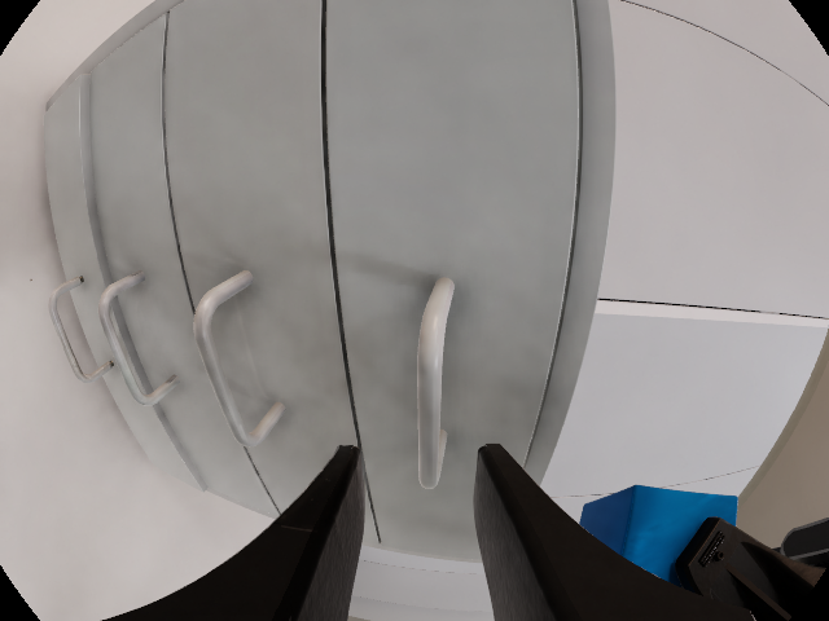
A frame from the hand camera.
Prompt: From the wrist camera view, how far is the spot at (437,280) from the fingertips? A rough figure will do.
Response: 2 in

Prompt: To line the hand up with the spot at (562,373), how far left or right, and how far up or down? A rough figure will do.
Response: right by 2 in, then up by 0 in

Prompt: In the direction the gripper is pointing, how far off is the spot at (487,227)? A rough figure will do.
Response: 1 in

Prompt: What translation, sideways and vertical only, points the jaws at the spot at (487,227)? A rough figure will do.
Response: right by 1 in, then up by 2 in

